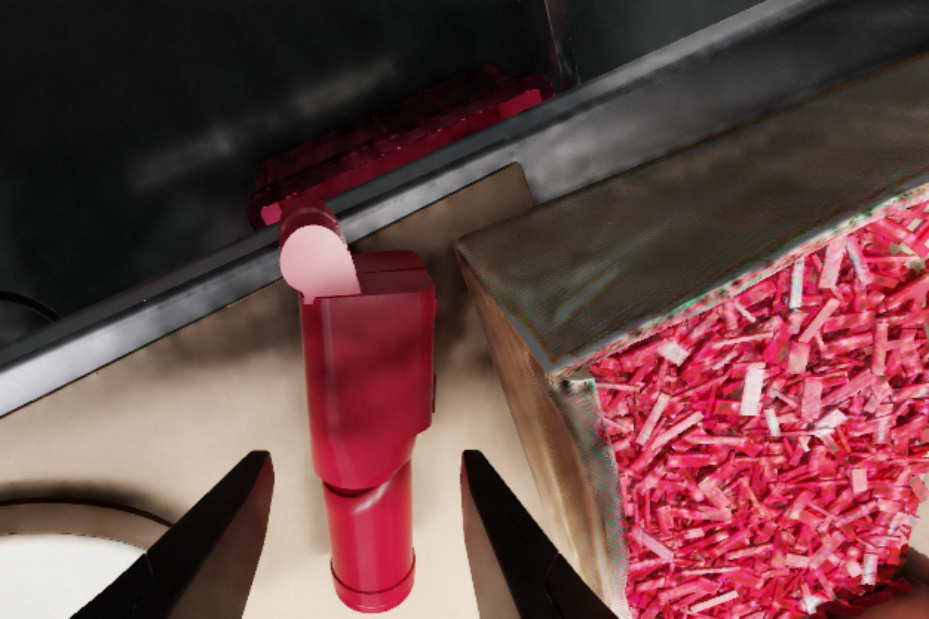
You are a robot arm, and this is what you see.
pixel (716,348) lateral displacement from the gripper axis:
right by 4.0 inches
fingertips → pixel (732,171):
4.1 inches
viewer distance to pixel (716,348):
7.0 inches
